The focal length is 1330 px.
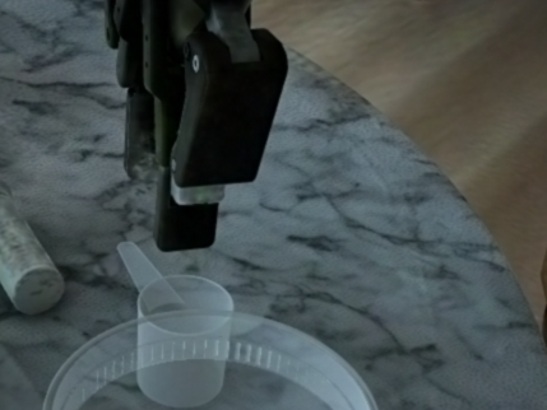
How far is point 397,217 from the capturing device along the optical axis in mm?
809

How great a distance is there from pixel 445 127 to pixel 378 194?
1597 mm

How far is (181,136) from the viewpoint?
0.421 m

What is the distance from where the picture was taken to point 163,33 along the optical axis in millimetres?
431

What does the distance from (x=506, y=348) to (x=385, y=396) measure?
8.3 centimetres

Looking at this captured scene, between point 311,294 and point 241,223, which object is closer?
point 311,294

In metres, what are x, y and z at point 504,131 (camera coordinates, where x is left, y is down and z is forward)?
(-0.419, -0.133, 2.410)

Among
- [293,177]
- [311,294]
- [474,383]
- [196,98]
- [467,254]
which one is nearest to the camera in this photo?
[196,98]

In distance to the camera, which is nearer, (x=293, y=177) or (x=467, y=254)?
(x=467, y=254)

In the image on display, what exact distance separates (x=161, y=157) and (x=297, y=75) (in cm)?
50.6

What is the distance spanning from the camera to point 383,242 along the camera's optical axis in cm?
78.5

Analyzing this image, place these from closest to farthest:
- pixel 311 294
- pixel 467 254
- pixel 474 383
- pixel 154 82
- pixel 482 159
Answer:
pixel 154 82, pixel 474 383, pixel 311 294, pixel 467 254, pixel 482 159

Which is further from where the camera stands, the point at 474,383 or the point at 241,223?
the point at 241,223

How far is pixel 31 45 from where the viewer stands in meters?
0.943

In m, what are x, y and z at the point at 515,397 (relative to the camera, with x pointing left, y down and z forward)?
(-0.125, 0.100, 0.682)

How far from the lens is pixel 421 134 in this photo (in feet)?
7.786

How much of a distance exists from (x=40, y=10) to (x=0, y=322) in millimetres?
363

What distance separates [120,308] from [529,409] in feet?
0.725

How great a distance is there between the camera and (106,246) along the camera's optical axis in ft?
2.477

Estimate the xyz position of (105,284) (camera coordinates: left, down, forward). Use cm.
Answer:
(9.2, 4.4, 72.6)

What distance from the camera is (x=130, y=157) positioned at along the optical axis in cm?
50.8

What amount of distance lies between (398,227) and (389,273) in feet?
0.157

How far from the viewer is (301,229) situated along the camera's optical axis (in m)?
0.788
